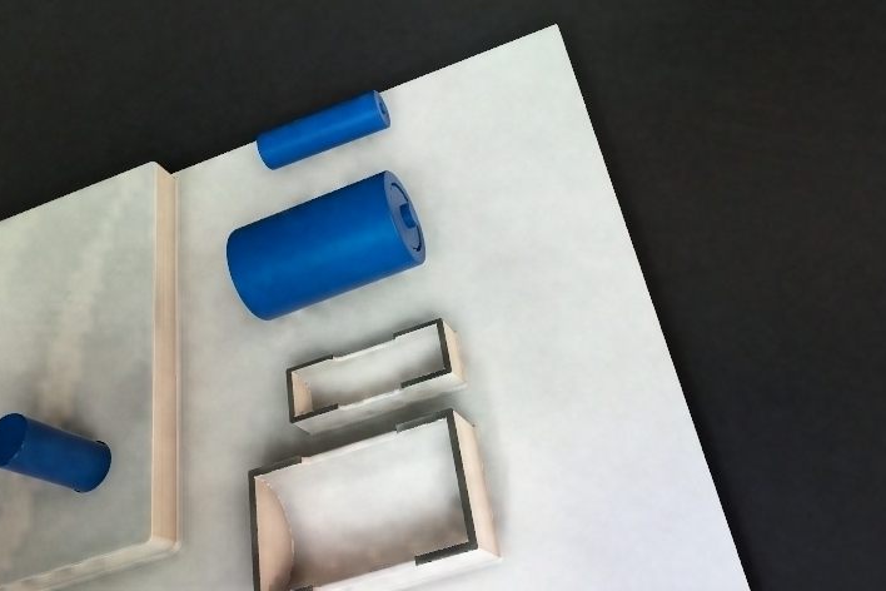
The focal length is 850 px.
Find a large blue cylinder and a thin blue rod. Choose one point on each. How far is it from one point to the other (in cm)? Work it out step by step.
Large blue cylinder: pixel (309, 251), depth ≈ 27.1 cm
Thin blue rod: pixel (319, 130), depth ≈ 31.8 cm
Offset across the image ≈ 4.4 cm
Depth offset = 31.8 - 27.1 = 4.7 cm
Distance = √(offset across the image² + depth offset²) = √(4.4² + 4.7²) = 6.4 cm
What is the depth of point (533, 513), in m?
0.241
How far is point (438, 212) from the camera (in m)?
0.299
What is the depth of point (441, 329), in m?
0.262
